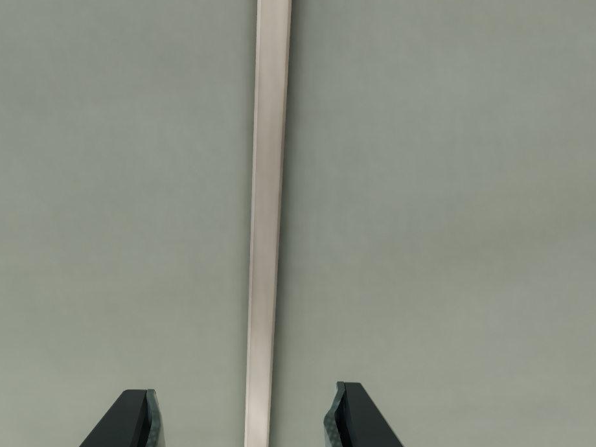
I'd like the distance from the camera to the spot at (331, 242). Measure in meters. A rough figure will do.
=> 0.17 meters
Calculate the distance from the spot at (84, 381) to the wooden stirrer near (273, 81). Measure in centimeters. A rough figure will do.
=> 9 centimeters
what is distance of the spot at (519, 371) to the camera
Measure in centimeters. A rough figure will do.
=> 19 centimeters
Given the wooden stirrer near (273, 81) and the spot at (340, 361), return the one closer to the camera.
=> the wooden stirrer near (273, 81)
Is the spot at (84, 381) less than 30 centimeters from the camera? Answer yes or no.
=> yes
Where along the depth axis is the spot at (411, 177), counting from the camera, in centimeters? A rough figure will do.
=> 16 centimeters
